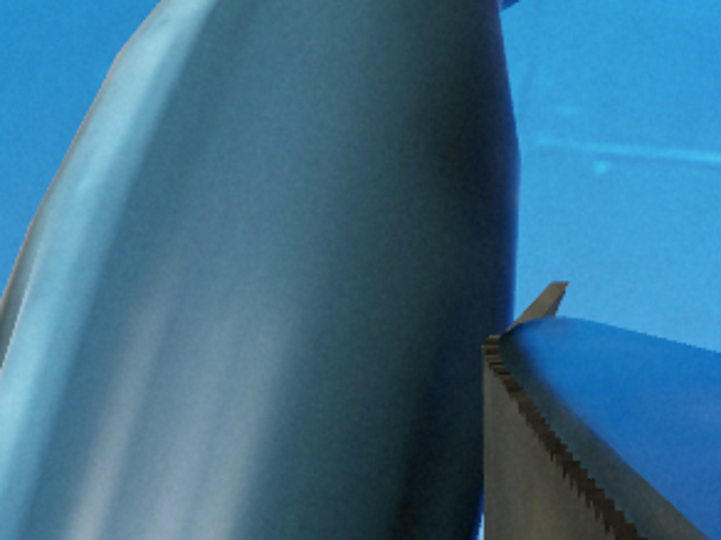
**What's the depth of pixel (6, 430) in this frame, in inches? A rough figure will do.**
3 inches, roughly.

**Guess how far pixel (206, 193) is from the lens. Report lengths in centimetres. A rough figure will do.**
It's about 8 centimetres away.

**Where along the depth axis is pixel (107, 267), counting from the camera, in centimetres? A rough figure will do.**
About 8 centimetres from the camera.

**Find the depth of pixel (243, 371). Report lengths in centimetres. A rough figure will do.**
About 7 centimetres from the camera.

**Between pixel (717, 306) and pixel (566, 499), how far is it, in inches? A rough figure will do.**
Close to 9 inches.

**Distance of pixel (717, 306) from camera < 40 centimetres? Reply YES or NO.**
YES

